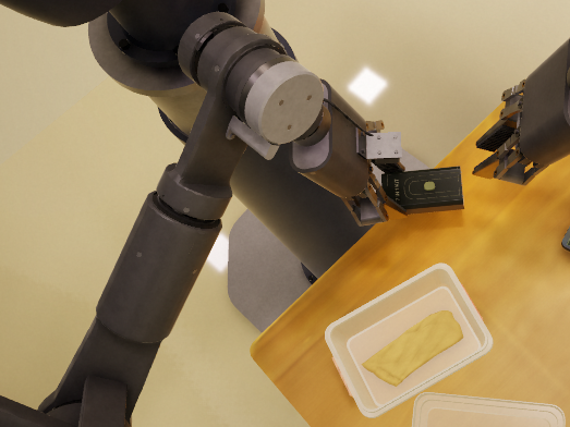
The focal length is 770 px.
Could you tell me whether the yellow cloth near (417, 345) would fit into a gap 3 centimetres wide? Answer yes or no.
No

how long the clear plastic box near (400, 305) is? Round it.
About 16 centimetres.

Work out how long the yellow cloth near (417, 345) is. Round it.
That's around 11 centimetres.

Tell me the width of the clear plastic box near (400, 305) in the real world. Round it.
It measures about 11 centimetres.

